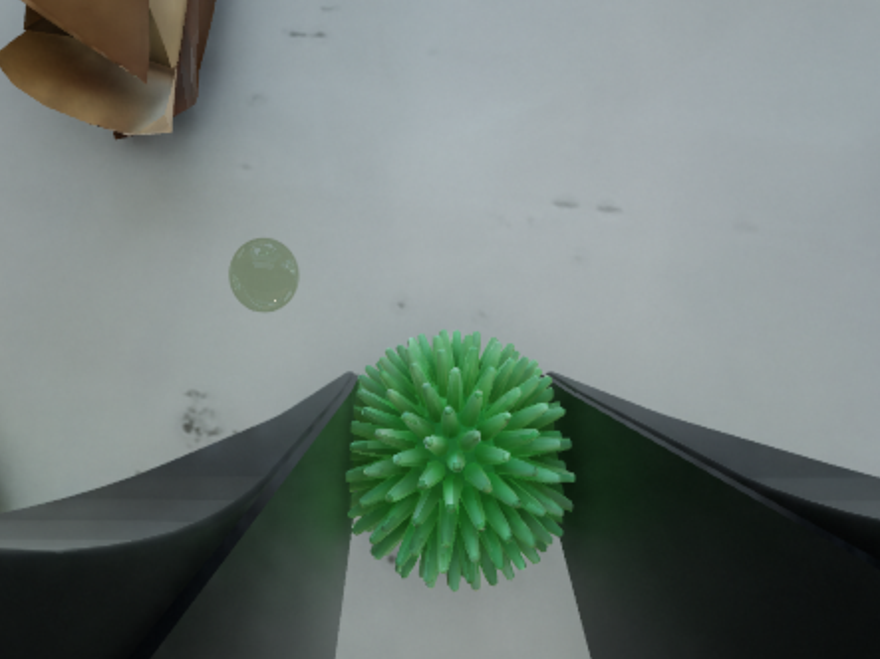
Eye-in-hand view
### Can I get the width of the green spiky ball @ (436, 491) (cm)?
About 3.3 cm across.

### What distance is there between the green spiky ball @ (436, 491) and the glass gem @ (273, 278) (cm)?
Just about 8.2 cm.

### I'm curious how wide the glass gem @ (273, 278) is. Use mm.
I'd say 18 mm.

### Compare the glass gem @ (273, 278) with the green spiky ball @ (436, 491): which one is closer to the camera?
The green spiky ball, by the look of it.

